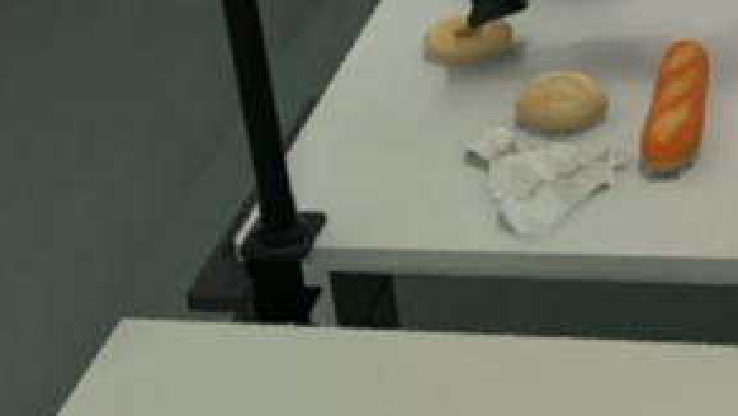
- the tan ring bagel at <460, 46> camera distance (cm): 191
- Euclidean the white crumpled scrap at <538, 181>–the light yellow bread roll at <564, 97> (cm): 15
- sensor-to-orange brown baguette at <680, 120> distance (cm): 164
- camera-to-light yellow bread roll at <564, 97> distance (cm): 172
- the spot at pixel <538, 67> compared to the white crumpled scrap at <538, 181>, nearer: white crumpled scrap at <538, 181>
